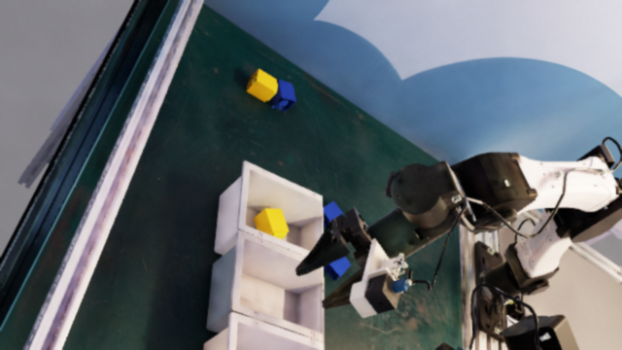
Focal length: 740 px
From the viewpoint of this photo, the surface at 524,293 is 1.3m away.
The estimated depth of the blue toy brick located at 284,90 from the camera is 1.3m.
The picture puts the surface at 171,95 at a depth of 1.1m.
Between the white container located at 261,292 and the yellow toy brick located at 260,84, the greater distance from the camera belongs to the yellow toy brick.
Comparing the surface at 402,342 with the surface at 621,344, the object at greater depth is the surface at 621,344.
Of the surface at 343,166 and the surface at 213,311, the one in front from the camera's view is the surface at 213,311.
